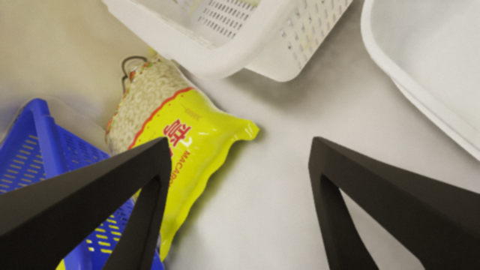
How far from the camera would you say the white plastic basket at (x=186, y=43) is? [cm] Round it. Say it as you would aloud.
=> sixteen centimetres
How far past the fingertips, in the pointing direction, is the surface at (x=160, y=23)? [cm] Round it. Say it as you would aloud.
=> twelve centimetres
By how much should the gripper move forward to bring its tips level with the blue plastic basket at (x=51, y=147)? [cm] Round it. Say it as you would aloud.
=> ten centimetres
